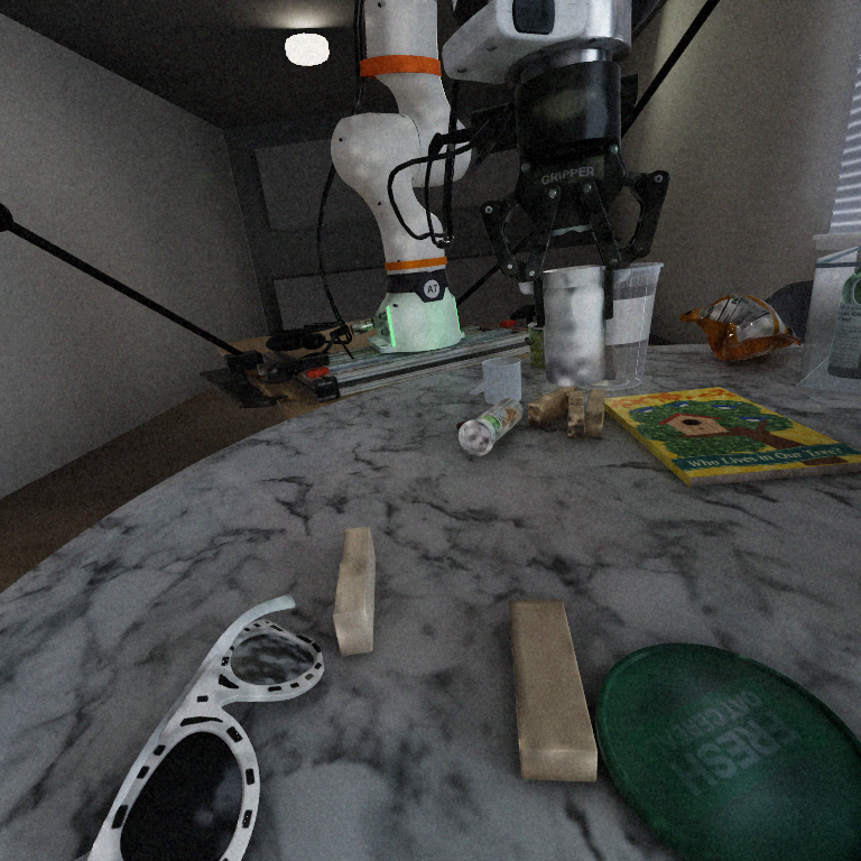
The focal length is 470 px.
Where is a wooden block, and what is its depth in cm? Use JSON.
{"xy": [544, 716], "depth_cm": 16.8}
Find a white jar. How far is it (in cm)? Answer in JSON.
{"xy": [565, 312], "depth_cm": 37.5}
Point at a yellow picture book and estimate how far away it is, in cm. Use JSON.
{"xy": [714, 425], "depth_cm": 41.4}
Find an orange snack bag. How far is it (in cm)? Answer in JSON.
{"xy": [727, 326], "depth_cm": 63.0}
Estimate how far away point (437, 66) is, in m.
0.73
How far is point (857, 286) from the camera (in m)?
0.48
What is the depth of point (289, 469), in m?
0.45
